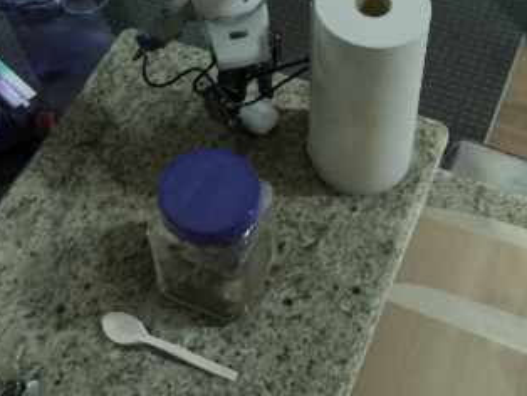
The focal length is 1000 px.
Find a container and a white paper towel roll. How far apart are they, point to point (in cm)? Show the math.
Container: at (239, 267), depth: about 109.0 cm
White paper towel roll: at (348, 118), depth: about 117.6 cm
Gap across the image: about 20.2 cm
Depth gap = 117.6 - 109.0 = 8.6 cm
Straight-line distance = sqrt(gap across the image^2 + depth gap^2) = sqrt(20.2^2 + 8.6^2) = 22.0 cm
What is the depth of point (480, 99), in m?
2.635
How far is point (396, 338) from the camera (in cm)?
125.0
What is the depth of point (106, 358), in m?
1.151
